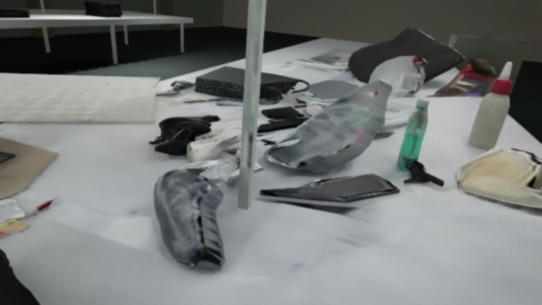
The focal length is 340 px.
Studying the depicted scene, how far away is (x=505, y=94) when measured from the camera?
1.19 m

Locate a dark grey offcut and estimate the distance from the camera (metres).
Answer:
(324, 191), 0.842 metres

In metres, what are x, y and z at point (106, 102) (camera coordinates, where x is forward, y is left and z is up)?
(1.400, 0.671, 0.205)

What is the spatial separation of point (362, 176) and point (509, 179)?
14.73 inches

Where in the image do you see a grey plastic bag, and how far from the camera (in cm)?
(181,233), 60.0 cm

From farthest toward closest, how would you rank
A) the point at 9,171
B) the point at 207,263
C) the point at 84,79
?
the point at 84,79 → the point at 9,171 → the point at 207,263

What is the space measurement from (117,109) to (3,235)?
2.549 feet

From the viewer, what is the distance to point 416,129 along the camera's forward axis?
0.96 m

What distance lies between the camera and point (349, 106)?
1029 mm

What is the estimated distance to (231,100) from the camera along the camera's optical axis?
1592 mm

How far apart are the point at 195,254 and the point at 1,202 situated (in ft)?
1.48

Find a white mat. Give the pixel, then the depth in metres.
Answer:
[116,102], 1.411 metres

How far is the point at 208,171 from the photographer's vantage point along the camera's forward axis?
686 millimetres

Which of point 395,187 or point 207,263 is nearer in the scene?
point 207,263

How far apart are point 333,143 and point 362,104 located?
16.1cm

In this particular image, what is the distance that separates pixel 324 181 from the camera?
898mm

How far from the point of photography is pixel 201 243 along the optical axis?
1.902 feet

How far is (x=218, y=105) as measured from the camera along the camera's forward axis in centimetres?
149.8

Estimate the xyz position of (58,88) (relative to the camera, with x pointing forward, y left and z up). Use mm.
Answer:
(1525, 945, 284)

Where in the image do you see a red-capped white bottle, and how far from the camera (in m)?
(487, 139), 1.243 m

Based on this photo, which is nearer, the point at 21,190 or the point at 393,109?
the point at 21,190
